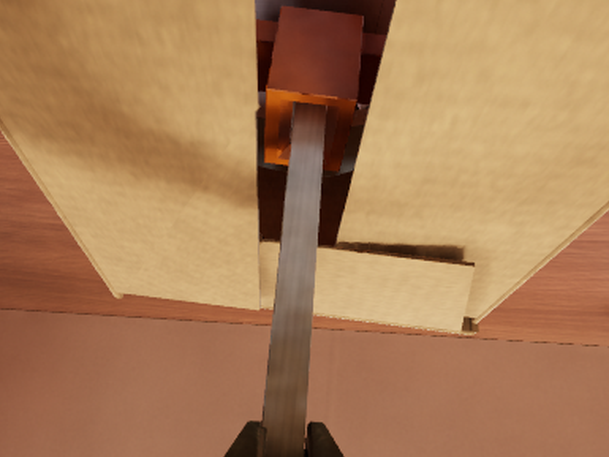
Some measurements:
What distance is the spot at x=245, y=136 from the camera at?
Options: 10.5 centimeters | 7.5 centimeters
10.5 centimeters
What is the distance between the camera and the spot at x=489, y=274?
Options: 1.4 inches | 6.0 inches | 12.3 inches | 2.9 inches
6.0 inches
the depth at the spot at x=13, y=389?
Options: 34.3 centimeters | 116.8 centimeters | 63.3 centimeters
63.3 centimeters
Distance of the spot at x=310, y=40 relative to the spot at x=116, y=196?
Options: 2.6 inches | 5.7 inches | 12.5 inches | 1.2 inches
2.6 inches
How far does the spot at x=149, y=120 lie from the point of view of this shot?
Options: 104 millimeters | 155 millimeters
104 millimeters
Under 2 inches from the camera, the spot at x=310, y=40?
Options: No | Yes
No
